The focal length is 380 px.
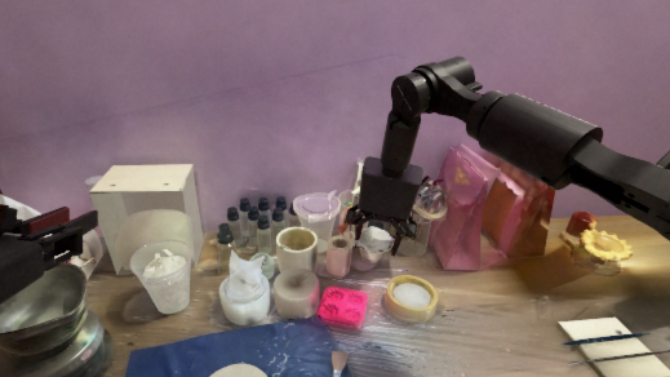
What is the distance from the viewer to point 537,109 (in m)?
0.399

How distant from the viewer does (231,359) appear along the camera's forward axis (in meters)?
0.570

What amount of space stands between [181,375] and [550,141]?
22.33 inches

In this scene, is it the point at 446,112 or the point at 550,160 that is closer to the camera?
the point at 550,160

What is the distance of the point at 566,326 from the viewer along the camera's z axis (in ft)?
2.122

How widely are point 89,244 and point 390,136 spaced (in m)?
0.595

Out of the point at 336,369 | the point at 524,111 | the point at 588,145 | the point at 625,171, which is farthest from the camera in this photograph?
the point at 336,369

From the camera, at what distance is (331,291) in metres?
0.695

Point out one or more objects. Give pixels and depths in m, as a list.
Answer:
- yellowish ring (411, 315): 0.638 m
- blue mat (310, 346): 0.597 m
- white scalloped cup (368, 245): 0.734 m
- white round container (248, 278): 0.632 m

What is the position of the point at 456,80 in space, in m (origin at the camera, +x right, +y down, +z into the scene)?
(0.155, -0.138, 0.490)

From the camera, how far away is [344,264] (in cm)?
72.8

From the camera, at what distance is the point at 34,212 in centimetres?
65.4

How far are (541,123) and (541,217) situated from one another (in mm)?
465

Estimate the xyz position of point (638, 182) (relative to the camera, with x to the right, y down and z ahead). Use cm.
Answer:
(25.9, -0.5, 32.9)

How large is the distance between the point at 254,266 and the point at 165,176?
239 mm

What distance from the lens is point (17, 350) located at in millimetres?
448

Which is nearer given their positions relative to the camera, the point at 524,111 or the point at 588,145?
the point at 588,145

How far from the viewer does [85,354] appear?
1.667 ft
